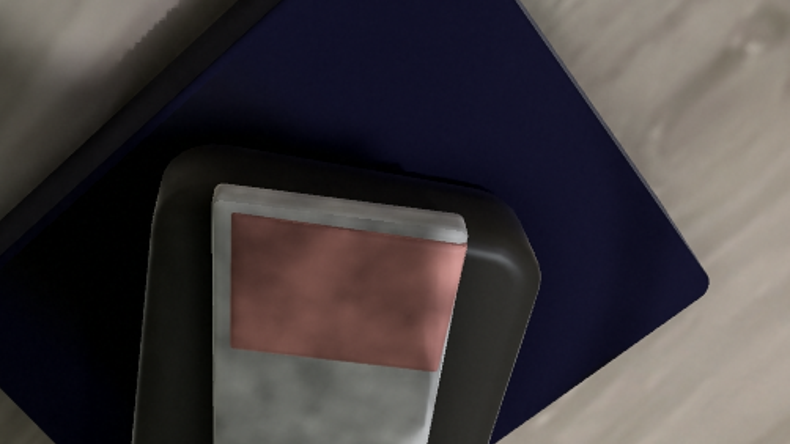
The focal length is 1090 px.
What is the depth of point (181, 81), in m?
0.249
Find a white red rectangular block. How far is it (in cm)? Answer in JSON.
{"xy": [301, 351], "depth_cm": 22.7}
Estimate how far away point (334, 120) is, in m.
0.242
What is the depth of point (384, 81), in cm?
23.7
